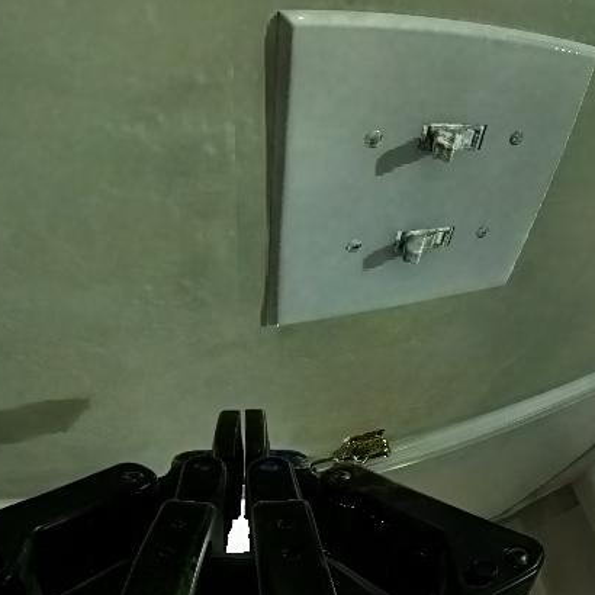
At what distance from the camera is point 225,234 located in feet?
0.500

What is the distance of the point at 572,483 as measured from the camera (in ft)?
4.494

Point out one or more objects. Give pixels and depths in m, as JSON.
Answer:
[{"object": "switch plate", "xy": [337, 102], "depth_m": 0.122}]

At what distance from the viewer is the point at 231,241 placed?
15.5 cm

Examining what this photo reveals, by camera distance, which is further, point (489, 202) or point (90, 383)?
point (90, 383)

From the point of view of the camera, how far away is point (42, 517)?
0.261ft

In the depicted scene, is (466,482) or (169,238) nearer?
(169,238)

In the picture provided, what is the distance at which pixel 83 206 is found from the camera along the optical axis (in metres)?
0.128

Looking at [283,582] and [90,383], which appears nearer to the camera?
[283,582]

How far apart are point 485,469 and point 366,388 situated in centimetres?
41.7

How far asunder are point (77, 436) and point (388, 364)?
7.16 inches

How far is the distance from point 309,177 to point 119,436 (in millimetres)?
187

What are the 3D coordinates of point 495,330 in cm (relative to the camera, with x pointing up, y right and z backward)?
(-2.1, 12.2, -26.0)

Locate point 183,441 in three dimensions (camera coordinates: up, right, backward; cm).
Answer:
(-8.9, -6.8, -26.1)

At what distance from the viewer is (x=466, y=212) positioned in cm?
17.2

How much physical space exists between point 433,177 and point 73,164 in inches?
4.76

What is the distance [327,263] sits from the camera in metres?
0.173

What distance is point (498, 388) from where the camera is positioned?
33.7 centimetres
